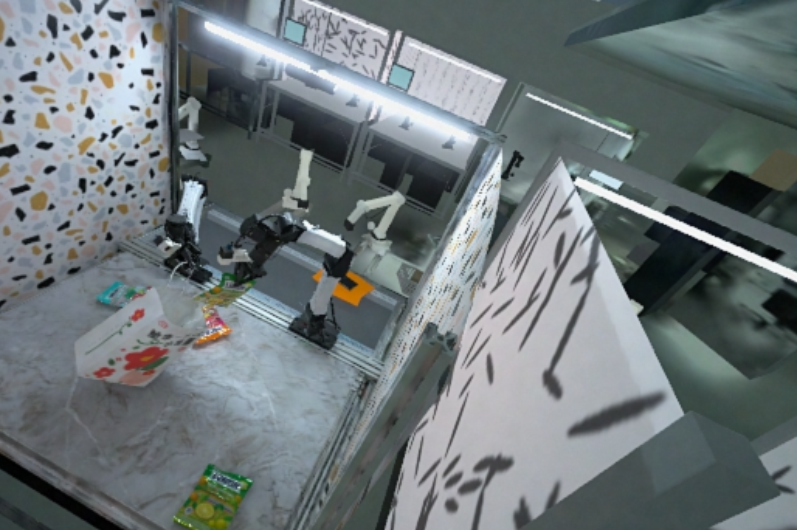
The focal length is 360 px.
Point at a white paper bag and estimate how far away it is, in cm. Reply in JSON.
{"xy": [160, 333], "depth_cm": 98.6}
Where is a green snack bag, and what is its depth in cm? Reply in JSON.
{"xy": [222, 292], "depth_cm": 110.3}
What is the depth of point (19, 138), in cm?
107.8
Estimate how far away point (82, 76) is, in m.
1.171
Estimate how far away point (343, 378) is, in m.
1.387
